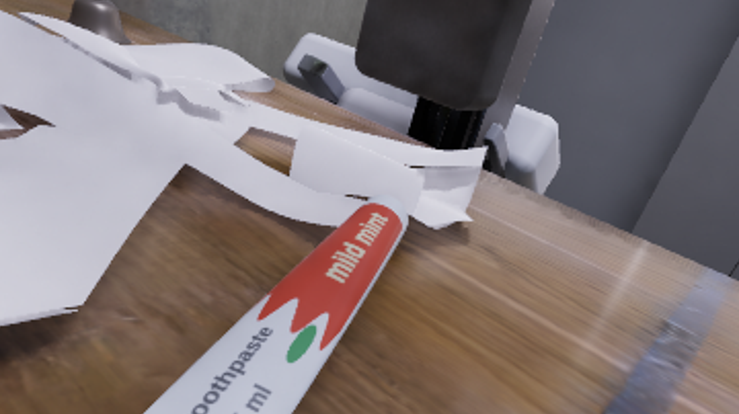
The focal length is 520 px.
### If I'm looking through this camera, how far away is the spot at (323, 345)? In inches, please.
7.0 in

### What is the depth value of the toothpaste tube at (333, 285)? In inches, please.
8.1 in

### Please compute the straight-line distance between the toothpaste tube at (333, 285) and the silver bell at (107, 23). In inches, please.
20.8 in

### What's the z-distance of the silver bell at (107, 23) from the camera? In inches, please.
23.3 in

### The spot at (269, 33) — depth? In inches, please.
63.3 in

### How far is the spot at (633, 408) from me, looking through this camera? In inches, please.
8.1 in

